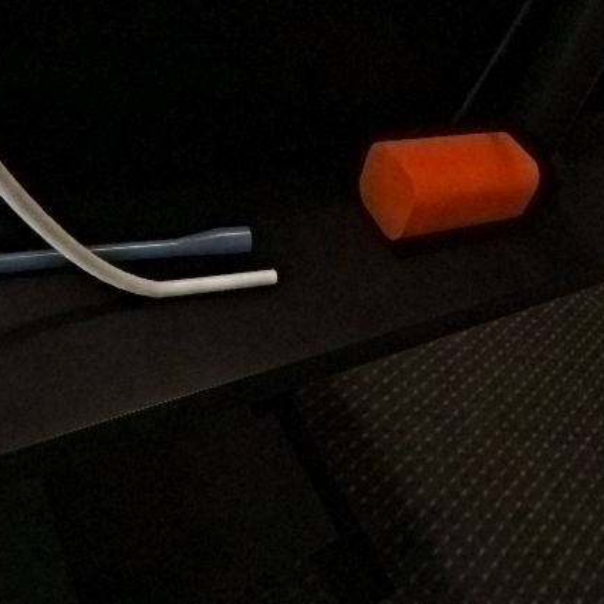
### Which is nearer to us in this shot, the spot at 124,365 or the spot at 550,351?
the spot at 124,365

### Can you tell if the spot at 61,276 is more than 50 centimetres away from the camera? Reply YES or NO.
NO

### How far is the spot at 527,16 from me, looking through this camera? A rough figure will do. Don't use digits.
twenty-five centimetres

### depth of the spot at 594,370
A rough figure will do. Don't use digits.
one hundred fifteen centimetres

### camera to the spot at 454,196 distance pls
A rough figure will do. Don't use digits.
twenty-three centimetres

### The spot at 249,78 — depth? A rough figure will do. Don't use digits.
twenty-two centimetres

